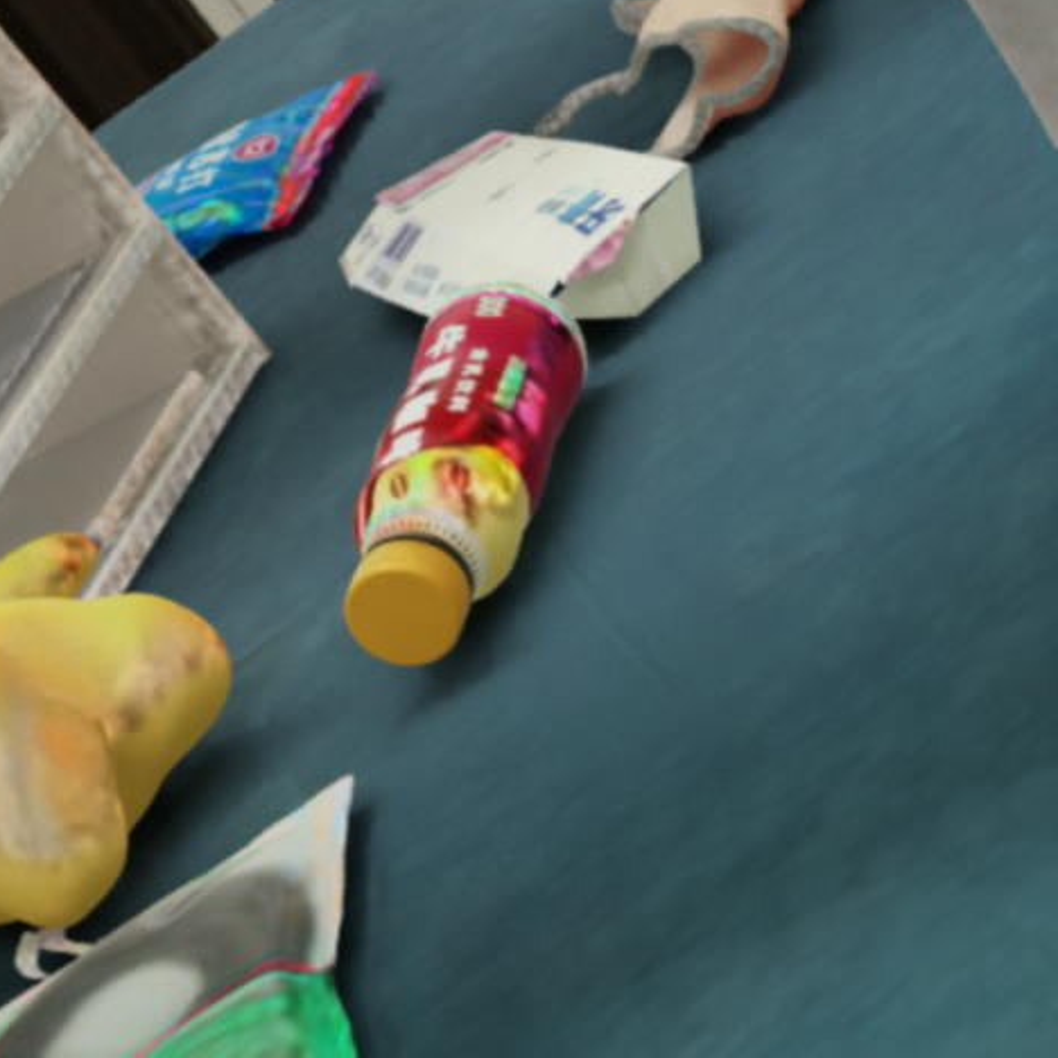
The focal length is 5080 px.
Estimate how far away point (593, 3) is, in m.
2.058
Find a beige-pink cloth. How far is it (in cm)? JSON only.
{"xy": [713, 10], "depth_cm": 182.0}
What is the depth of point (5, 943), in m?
1.637
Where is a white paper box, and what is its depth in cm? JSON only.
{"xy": [430, 227], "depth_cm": 184.5}
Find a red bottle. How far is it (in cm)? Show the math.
Pixel: (471, 367)
Opposite edges: (398, 402), (551, 463)
Size in the image = sqrt((551 - 398)**2 + (463 - 402)**2) = 165 px
True size ~ 5.3 cm
Distance from the camera = focal length * true size / size in the image = 5080 * 5.3 / 165 = 163.2 cm
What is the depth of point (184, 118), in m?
2.337
